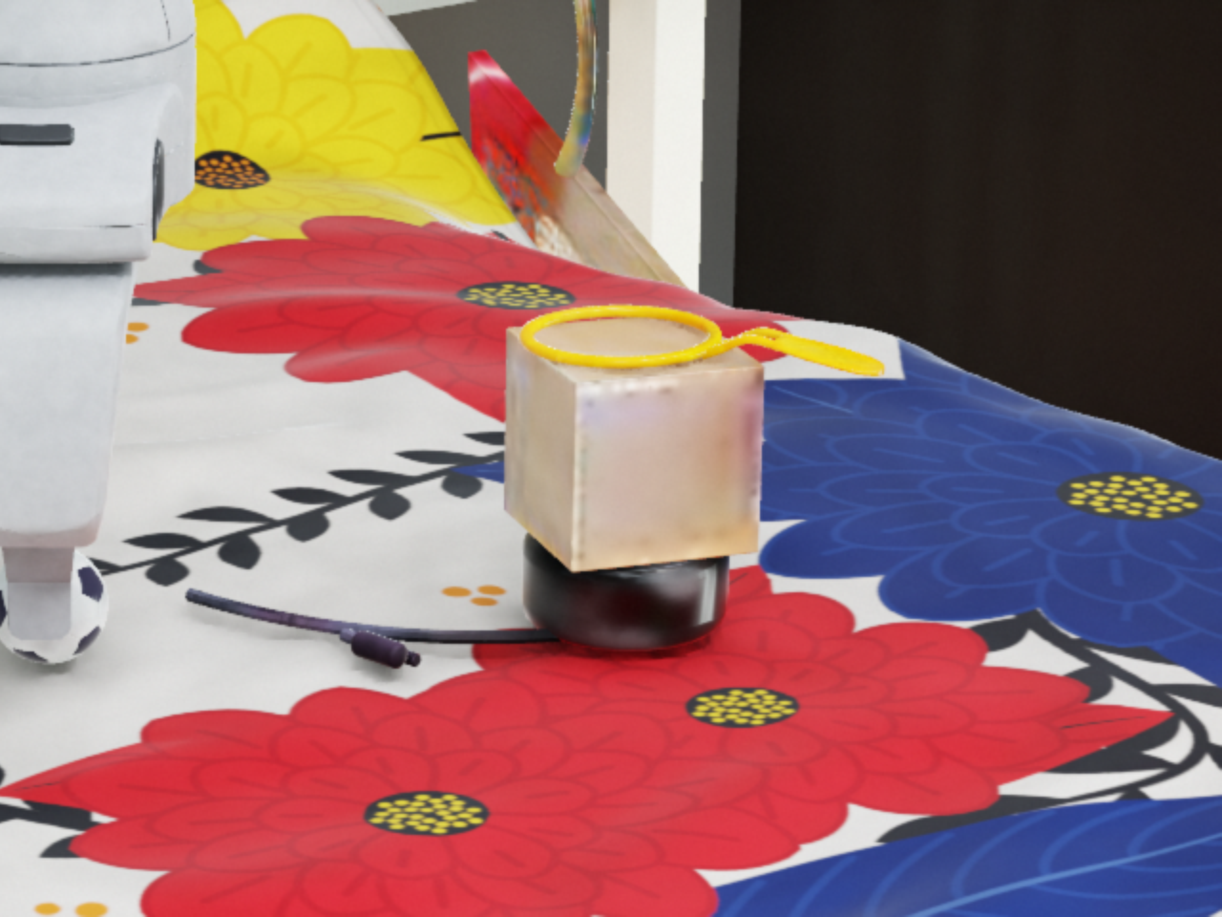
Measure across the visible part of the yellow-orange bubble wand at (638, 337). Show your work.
Actual size ≈ 9.0 cm
Opposite edges: (519, 334), (824, 342)
Apparent size = √((824 − 519)² + (342 − 334)²) = 305 px
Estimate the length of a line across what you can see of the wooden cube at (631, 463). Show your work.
Actual size ≈ 5.9 cm
Opposite edges: (628, 565), (635, 368)
Apparent size = √((635 − 628)² + (565 − 368)²) = 197 px
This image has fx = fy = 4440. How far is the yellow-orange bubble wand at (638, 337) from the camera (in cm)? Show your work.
Depth = focal length × actual size ÷ apparent size = 4440 × 9.0 ÷ 305 = 131.0 cm
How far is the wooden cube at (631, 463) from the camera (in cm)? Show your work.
Depth = focal length × actual size ÷ apparent size = 4440 × 5.9 ÷ 197 = 133.0 cm
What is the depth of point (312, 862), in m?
1.17
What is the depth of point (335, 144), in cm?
184.3
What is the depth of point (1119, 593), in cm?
136.3
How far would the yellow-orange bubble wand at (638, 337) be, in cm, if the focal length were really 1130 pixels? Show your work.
Depth = focal length × actual size ÷ apparent size = 1130 × 9.0 ÷ 305 = 33.3 cm
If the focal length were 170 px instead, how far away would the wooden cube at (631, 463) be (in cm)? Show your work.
Depth = focal length × actual size ÷ apparent size = 170 × 5.9 ÷ 197 = 5.1 cm
